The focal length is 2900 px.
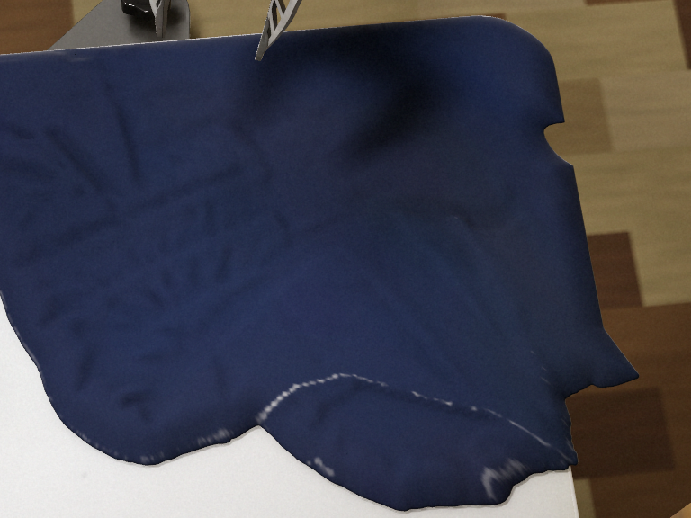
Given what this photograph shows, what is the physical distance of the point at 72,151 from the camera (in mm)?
2427

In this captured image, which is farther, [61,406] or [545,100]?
[545,100]

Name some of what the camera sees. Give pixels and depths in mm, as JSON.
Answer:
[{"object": "navy cloth", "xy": [391, 348], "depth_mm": 2346}]

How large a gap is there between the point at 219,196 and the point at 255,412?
7.77 inches

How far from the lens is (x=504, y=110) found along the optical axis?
8.074 feet

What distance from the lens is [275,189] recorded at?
2.413 meters

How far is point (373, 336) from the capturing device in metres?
2.350

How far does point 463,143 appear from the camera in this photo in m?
2.442

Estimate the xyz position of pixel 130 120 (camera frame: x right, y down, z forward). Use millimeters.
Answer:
(-182, -117, 2443)

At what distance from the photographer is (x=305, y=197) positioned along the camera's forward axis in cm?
240.9

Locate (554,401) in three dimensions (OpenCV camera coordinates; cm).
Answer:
(16.8, 11.5, 233.4)

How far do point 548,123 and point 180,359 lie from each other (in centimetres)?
38.7

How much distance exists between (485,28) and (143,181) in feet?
1.082

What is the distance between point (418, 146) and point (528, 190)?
100 millimetres

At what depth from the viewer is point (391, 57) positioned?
248.1 centimetres

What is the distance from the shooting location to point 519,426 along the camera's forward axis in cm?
231.3
